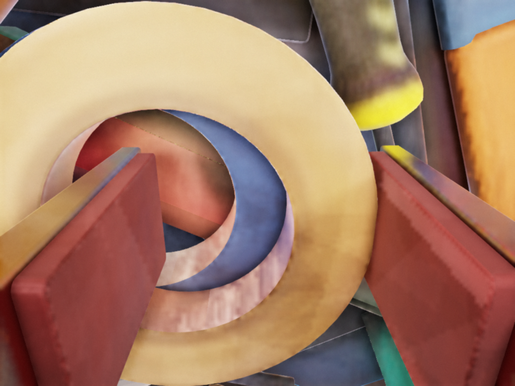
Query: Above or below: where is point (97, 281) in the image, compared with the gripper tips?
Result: Below.
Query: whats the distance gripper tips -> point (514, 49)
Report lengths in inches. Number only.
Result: 3
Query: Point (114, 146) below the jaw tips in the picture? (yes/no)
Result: No.
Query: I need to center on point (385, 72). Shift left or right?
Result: right
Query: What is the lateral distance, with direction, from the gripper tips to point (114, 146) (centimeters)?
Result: left by 3
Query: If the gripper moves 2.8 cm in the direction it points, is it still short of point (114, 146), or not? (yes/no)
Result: No.
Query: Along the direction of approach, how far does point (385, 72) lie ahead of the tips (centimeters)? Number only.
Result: 1
